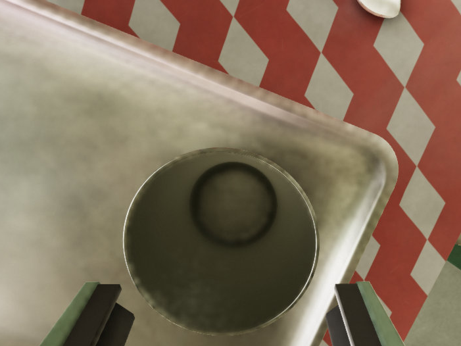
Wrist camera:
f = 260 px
1. How far is the steel cup at 213,251 from me, looking through this camera (millimeters)? Digits only.
148
2. I need the width of the steel cup at 213,251. Use millimeters. Digits only.
68
